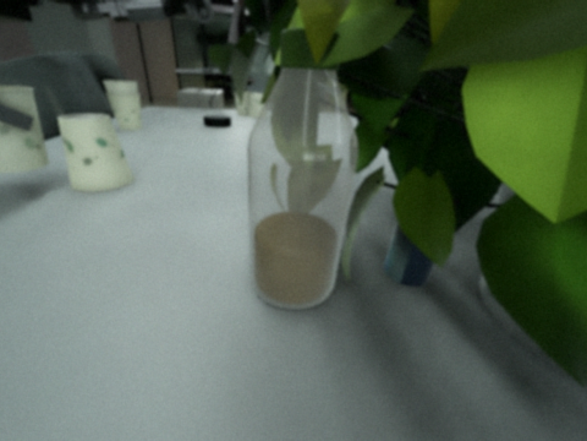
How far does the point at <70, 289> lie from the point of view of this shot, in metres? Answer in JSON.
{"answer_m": 0.174}
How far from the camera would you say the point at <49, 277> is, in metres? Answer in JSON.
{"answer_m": 0.183}
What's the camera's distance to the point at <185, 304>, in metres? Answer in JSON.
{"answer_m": 0.171}
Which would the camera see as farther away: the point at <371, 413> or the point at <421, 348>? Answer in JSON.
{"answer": "point at <421, 348>"}
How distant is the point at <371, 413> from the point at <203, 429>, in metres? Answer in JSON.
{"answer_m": 0.076}
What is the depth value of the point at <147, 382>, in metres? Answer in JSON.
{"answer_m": 0.126}
